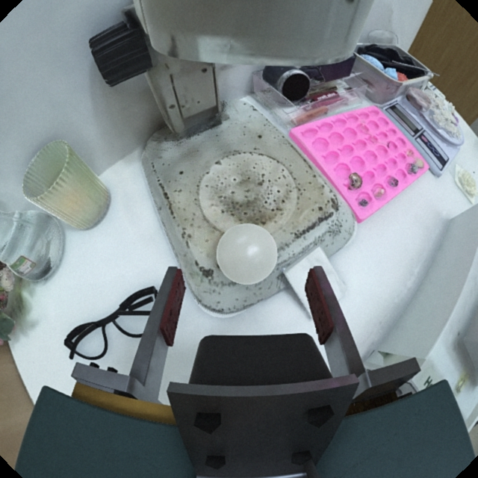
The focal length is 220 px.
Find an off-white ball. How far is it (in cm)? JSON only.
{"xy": [238, 259], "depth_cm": 14.8}
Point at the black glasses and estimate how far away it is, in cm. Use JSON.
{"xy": [128, 319], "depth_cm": 18.7}
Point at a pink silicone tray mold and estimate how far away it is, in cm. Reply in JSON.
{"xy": [378, 166], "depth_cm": 23.5}
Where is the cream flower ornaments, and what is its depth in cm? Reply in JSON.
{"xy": [441, 119], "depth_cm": 23.4}
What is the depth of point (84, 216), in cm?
19.8
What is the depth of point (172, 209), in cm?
20.6
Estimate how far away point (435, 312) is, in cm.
14.0
